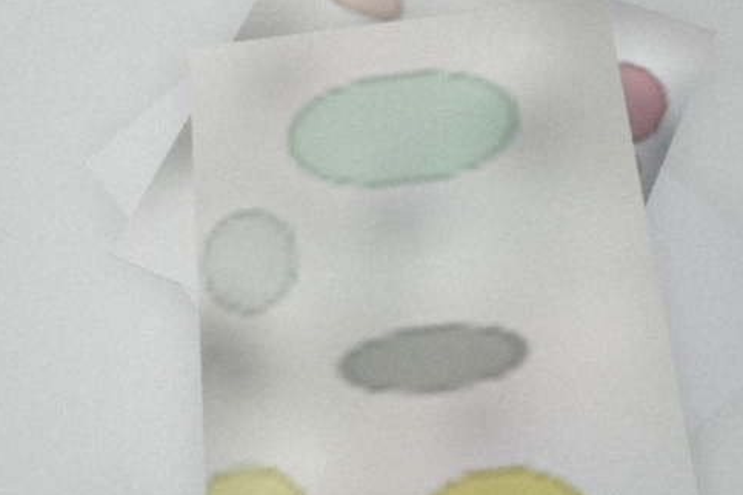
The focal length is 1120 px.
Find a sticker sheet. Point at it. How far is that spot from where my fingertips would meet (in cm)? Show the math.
Where the fingertips would meet: pixel (451, 477), depth ≈ 14.1 cm
Sticker sheet: pixel (509, 282), depth ≈ 17.5 cm
Ahead = object depth - fingertip depth = 17.5 - 14.1 = 3.4 cm
Right of the fingertips ≈ 1.1 cm
Down from the fingertips ≈ -2.5 cm
Total distance = √(ahead² + right² + down²) = √(3.4² + 1.1² + (-2.5)²) = 4.4 cm
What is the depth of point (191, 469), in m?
0.175
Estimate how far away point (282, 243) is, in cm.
18.0
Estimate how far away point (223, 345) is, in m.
0.175
